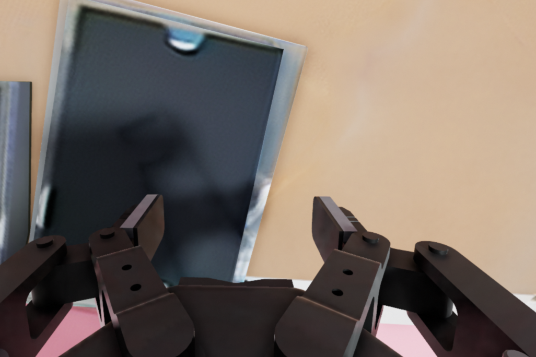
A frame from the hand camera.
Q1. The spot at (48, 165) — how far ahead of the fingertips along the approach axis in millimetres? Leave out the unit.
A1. 60

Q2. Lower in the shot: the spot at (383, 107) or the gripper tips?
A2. the gripper tips

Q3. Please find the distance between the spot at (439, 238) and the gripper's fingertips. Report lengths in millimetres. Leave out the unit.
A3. 206

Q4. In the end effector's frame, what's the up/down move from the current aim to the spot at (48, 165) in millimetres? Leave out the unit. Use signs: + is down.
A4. -6

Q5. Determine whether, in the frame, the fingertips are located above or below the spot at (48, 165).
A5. below

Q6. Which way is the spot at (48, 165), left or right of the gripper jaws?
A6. left

